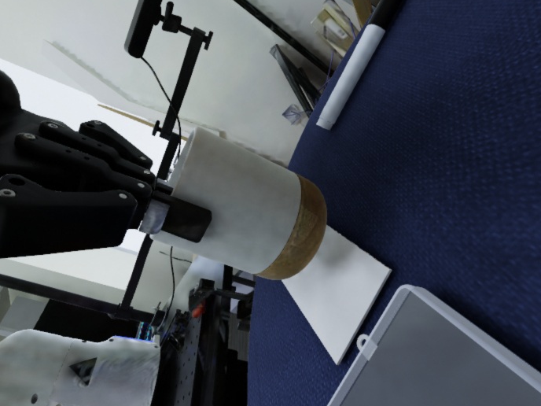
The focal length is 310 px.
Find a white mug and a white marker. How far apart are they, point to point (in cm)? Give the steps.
White mug: at (272, 212), depth ~ 19.7 cm
White marker: at (342, 90), depth ~ 31.9 cm
Offset across the image ~ 15.5 cm
Depth offset = 31.9 - 19.7 = 12.2 cm
Total distance = sqrt(offset across the image**2 + depth offset**2) = sqrt(15.5**2 + 12.2**2) = 19.7 cm
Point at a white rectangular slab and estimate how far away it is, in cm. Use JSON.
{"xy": [329, 294], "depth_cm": 23.8}
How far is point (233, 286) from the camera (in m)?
1.57
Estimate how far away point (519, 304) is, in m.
0.13
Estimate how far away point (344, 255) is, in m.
0.24
